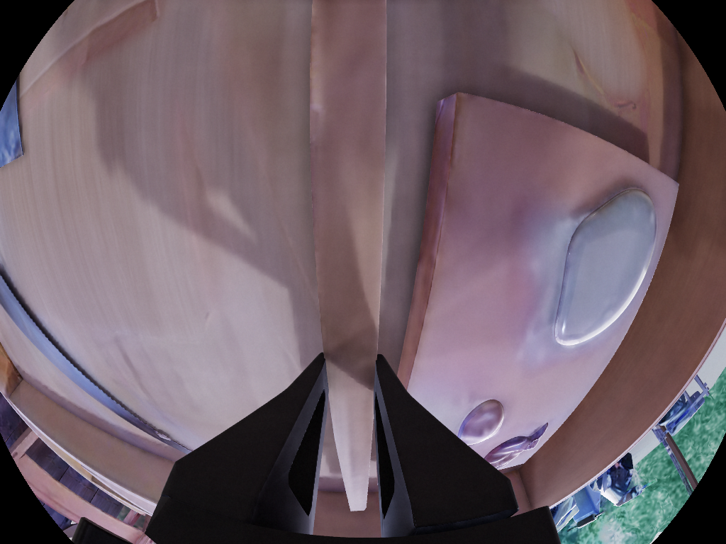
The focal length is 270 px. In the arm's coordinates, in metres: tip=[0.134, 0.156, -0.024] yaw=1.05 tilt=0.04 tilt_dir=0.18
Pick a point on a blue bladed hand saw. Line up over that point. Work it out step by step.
Blue bladed hand saw: at (81, 380)
Going straight down, the gripper lands at: (352, 324)
Offset right in the image ~ -0.303 m
Offset up in the image ~ -0.106 m
Image right, in the arm's axes = (cos(yaw), sin(yaw)) = (cos(1.05), sin(1.05)) = (0.498, 0.867)
Image up, in the arm's axes = (-sin(yaw), cos(yaw)) = (-0.867, 0.498)
Move = offset right * image right + offset up * image up = -0.303 * (0.498, 0.867) + (-0.106) * (-0.867, 0.498) = (-0.059, -0.315) m
New position = tip + move = (0.134, 0.156) + (-0.059, -0.315) = (0.075, -0.159) m
Distance to move = sqrt((-0.059)**2 + (-0.315)**2) = 0.320 m
Lined up to begin with (within 0.02 m)? 0.320 >= 0.02, so no
